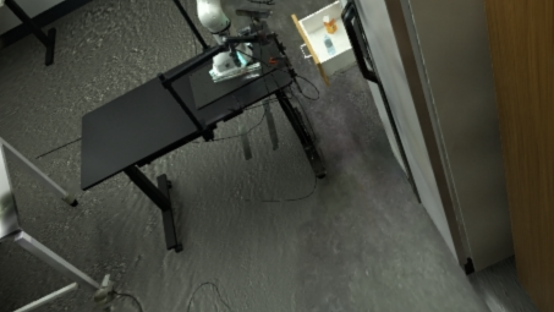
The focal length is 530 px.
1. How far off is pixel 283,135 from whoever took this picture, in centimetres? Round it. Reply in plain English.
Looking through the camera, pixel 283,135 is about 347 centimeters away.
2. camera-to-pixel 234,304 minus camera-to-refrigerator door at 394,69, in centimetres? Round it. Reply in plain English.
The depth of pixel 234,304 exceeds that of the refrigerator door at 394,69 by 121 centimeters.
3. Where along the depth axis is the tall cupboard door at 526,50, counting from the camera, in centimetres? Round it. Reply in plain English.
The tall cupboard door at 526,50 has a depth from the camera of 110 centimeters.
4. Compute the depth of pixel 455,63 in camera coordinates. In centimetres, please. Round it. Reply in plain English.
Pixel 455,63 lies at roughly 151 centimeters from the camera.
